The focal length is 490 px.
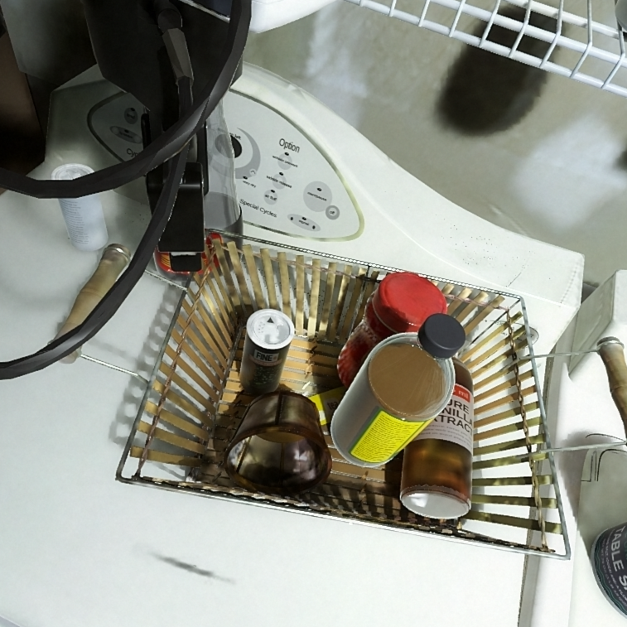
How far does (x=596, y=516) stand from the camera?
46.9 cm

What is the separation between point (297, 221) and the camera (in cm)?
58.6

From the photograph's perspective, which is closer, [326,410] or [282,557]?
[282,557]

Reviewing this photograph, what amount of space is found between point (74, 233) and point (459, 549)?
1.660ft

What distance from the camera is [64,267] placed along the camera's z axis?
54.5 centimetres

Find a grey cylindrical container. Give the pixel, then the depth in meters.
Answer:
[94,233], 0.550 meters

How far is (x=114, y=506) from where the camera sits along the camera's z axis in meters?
0.404

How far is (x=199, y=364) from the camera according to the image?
0.439 meters

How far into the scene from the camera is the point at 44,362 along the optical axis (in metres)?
0.143

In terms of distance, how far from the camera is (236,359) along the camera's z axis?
512 millimetres

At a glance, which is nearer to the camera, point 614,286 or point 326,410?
point 326,410

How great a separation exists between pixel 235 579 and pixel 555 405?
395mm

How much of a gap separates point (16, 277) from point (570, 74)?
1.819 feet

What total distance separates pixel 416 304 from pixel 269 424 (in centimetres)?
16.1

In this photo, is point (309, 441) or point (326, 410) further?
point (326, 410)

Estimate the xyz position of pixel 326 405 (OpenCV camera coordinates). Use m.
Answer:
(0.013, 0.093, 0.490)

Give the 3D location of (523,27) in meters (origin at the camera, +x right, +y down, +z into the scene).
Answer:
(0.158, -0.214, 0.380)

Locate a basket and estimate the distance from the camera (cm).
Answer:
[618,378], 40.5 cm

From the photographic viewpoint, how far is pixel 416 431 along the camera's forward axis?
0.382 meters
